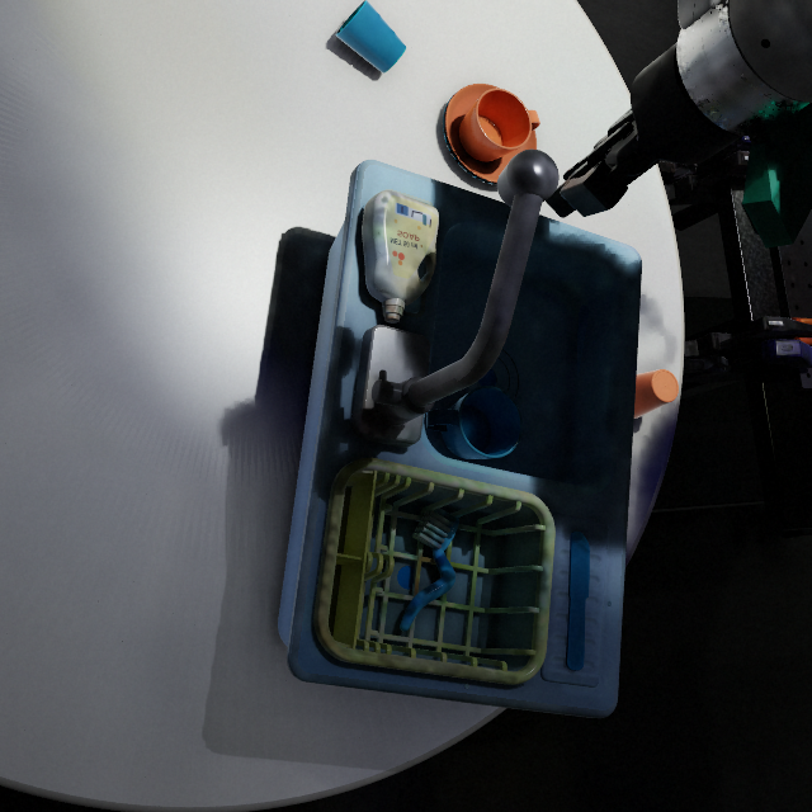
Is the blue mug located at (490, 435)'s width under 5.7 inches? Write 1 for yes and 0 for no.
1
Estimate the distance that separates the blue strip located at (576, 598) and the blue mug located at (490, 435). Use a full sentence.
Going straight from the blue strip located at (576, 598) to the blue mug located at (490, 435) covers 6.0 inches.
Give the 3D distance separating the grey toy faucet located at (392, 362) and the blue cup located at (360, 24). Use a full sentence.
A string stretched from the grey toy faucet located at (392, 362) to the blue cup located at (360, 24) would measure 12.9 inches.
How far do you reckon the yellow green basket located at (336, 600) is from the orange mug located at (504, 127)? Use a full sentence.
A straight line from the yellow green basket located at (336, 600) to the orange mug located at (504, 127) would be 18.6 inches long.
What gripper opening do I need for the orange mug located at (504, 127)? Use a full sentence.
To fit around the orange mug located at (504, 127), the fingers should spread 2.2 inches.
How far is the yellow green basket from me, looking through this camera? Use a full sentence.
In this image, the depth of the yellow green basket is roughly 30.4 inches.
